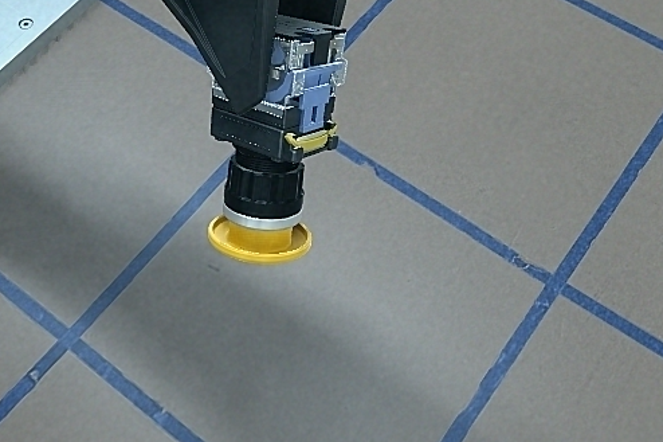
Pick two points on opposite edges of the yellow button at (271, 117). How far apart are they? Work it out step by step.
Real span ≈ 8.2 cm
Endpoints: (254, 263), (283, 15)
Span in pixels = √((283 − 254)² + (263 − 15)²) = 250 px
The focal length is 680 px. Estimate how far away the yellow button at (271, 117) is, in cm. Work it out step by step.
Distance from the camera = focal length × real span / span in pixels = 680 × 8.2 / 250 = 22.3 cm
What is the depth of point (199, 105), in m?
0.540
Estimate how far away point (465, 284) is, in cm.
47.6
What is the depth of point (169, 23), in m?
0.574
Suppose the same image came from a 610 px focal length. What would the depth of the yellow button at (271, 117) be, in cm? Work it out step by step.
Distance from the camera = focal length × real span / span in pixels = 610 × 8.2 / 250 = 20.0 cm
